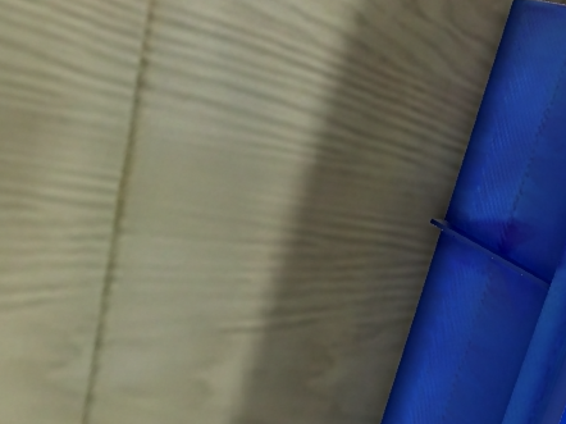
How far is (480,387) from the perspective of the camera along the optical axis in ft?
1.26

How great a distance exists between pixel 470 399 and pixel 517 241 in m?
0.07

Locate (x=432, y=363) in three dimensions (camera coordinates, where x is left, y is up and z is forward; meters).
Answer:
(-0.064, -0.065, 0.412)

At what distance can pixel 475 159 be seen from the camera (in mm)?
400

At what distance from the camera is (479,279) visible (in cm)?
39.2

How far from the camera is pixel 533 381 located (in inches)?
13.66

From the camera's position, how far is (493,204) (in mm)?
389

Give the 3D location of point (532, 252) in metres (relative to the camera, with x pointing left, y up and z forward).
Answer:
(-0.096, -0.016, 0.369)

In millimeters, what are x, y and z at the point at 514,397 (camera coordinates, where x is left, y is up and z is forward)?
(-85, -68, 354)

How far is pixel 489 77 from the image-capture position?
1.304ft

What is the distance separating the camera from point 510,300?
1.234 ft

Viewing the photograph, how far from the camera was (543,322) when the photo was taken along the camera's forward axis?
34.5 cm

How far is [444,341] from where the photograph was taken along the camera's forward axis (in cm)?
40.6

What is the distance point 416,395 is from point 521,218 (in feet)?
0.31

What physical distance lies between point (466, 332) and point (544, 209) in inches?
2.50
